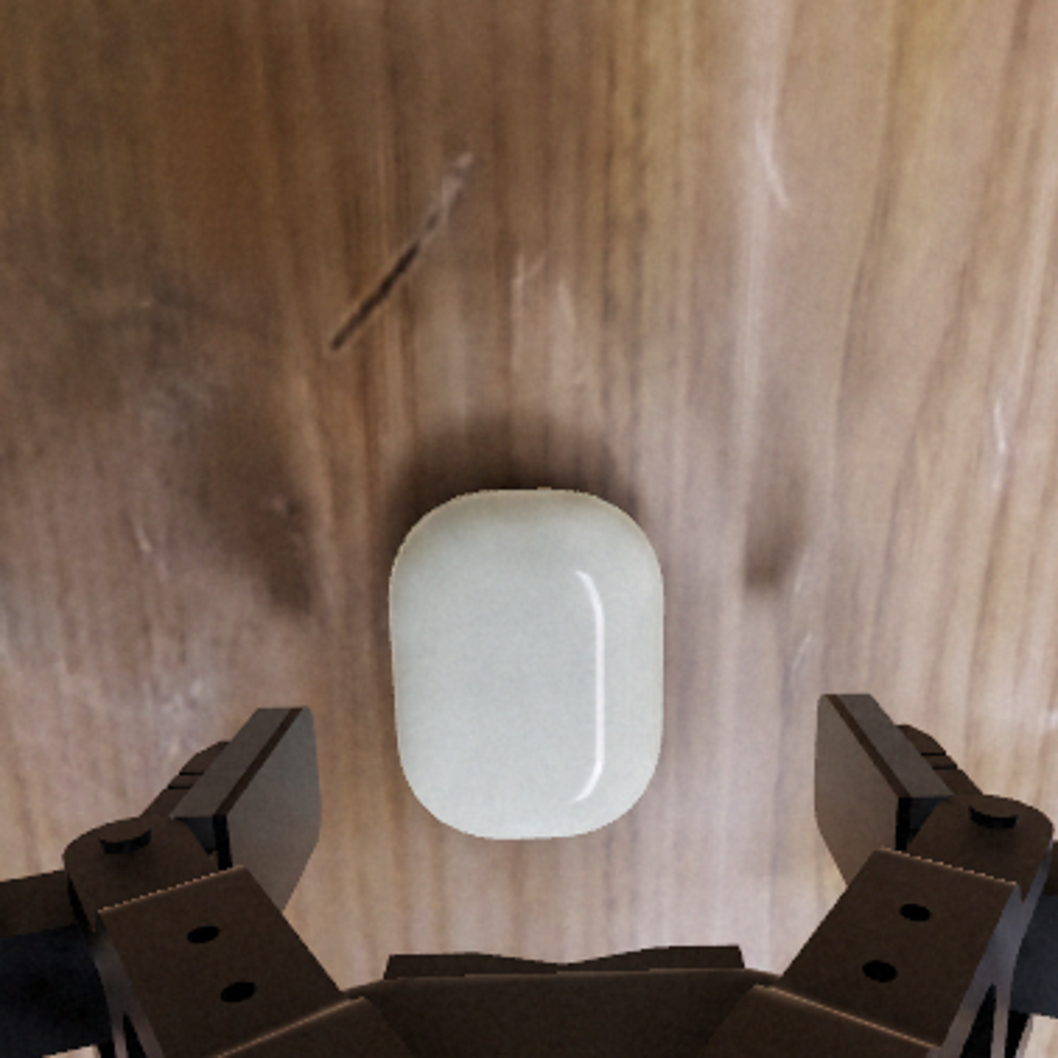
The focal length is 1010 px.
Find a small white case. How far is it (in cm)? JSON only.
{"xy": [577, 745], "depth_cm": 16.4}
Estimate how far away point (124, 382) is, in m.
0.17
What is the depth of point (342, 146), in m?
0.16
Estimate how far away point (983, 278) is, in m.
0.17
